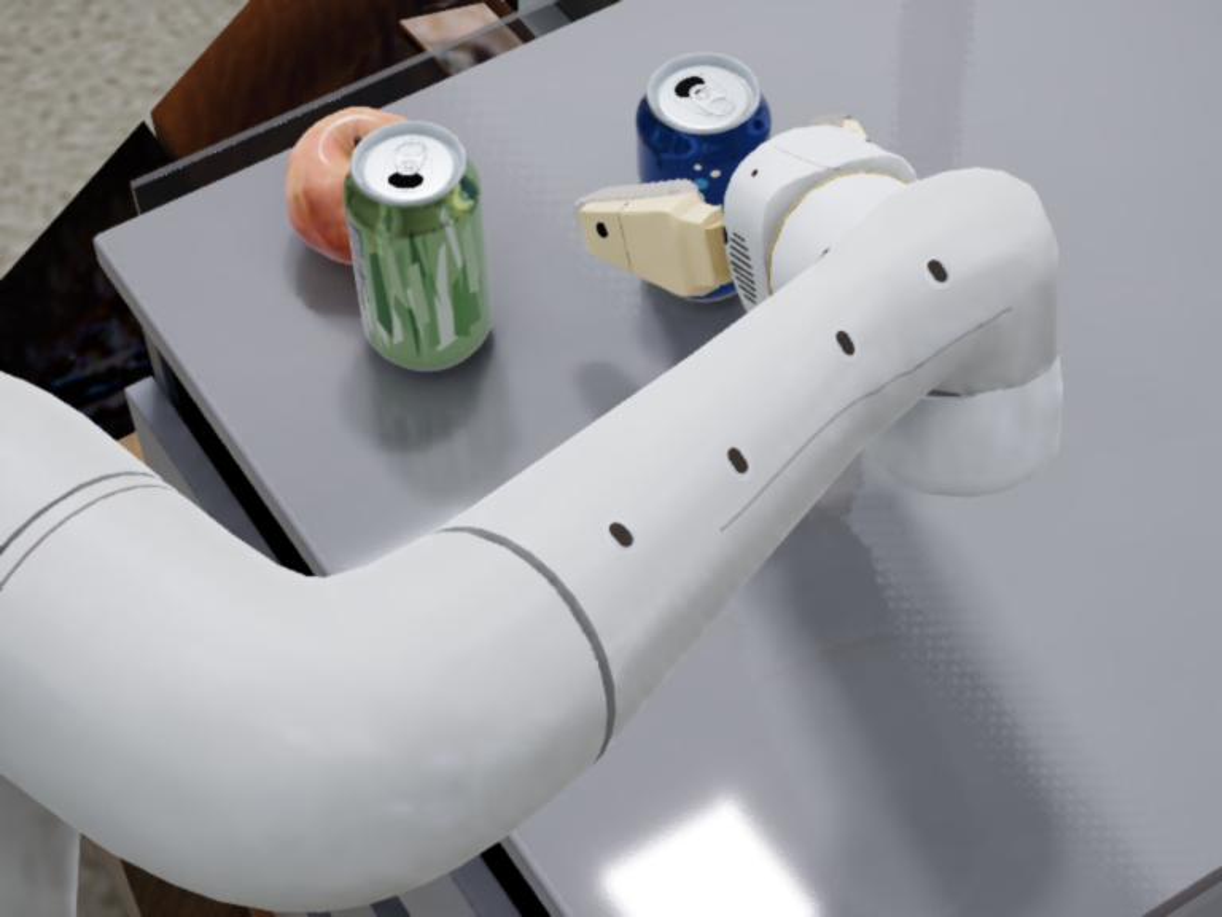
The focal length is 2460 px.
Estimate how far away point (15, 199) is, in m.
2.528
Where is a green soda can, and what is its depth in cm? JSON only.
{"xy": [414, 198], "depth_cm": 114.5}
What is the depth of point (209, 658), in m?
0.697
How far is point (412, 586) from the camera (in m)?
0.734
